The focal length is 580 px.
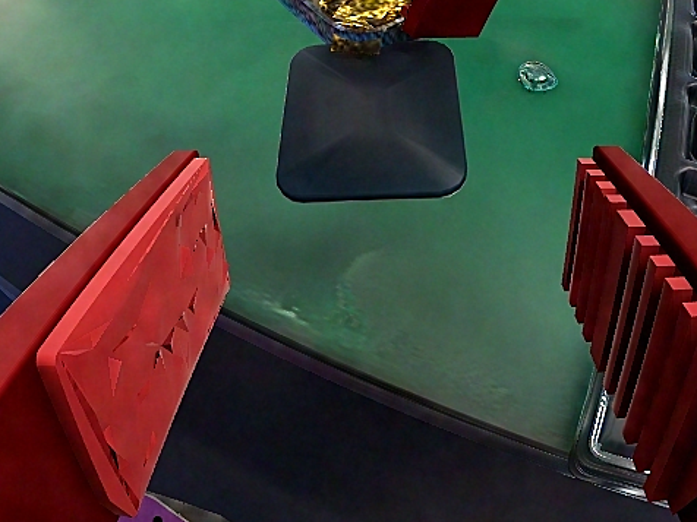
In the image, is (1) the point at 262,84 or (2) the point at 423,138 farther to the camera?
(1) the point at 262,84

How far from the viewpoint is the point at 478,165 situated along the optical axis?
0.910 ft

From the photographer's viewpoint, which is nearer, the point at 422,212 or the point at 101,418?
the point at 101,418

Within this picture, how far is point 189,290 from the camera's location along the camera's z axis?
7.0cm

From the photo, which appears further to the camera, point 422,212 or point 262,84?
point 262,84

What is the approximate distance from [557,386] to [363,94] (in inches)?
6.25

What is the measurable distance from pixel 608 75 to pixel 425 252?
0.16 m

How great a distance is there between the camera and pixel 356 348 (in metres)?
0.24

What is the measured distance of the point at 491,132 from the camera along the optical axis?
0.29 m

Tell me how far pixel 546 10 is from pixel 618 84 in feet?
0.25

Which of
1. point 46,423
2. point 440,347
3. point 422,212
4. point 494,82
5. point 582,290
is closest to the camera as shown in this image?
point 46,423

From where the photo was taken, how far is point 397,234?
10.33 inches

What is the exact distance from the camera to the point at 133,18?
0.37 metres

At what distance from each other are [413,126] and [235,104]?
23.0 centimetres

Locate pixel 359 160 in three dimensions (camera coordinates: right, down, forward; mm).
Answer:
(2, -19, 105)

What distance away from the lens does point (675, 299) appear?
0.04m

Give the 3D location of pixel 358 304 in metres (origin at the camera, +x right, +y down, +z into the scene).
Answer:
(0.004, 0.019, 0.247)

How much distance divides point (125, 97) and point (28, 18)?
0.17 meters

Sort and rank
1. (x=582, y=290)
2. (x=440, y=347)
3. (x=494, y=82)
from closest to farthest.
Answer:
(x=582, y=290), (x=440, y=347), (x=494, y=82)

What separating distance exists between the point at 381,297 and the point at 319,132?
5.73 inches

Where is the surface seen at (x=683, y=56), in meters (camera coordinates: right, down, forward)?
(0.187, -0.115, 0.272)

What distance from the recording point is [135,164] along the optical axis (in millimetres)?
300

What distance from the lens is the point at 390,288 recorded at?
0.818ft
